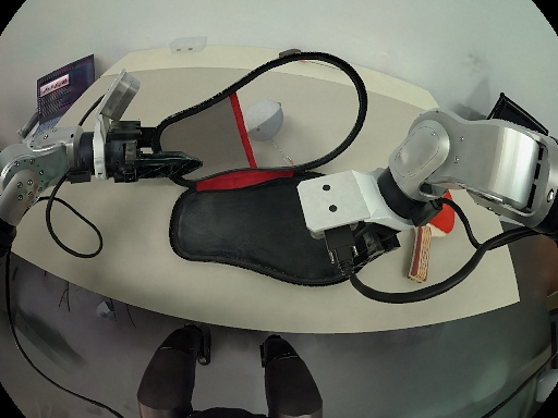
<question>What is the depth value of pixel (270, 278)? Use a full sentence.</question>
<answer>Pixel (270, 278) has a depth from the camera of 273 millimeters.</answer>
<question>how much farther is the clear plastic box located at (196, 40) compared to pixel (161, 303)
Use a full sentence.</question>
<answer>The front-to-back separation from pixel (161, 303) back to the clear plastic box located at (196, 40) is 331 millimeters.</answer>
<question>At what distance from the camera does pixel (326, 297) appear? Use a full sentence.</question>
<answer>In camera coordinates, pixel (326, 297) has a depth of 267 millimeters.</answer>
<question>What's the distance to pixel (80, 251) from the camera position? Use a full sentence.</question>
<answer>Pixel (80, 251) has a depth from the camera of 246 millimeters.</answer>
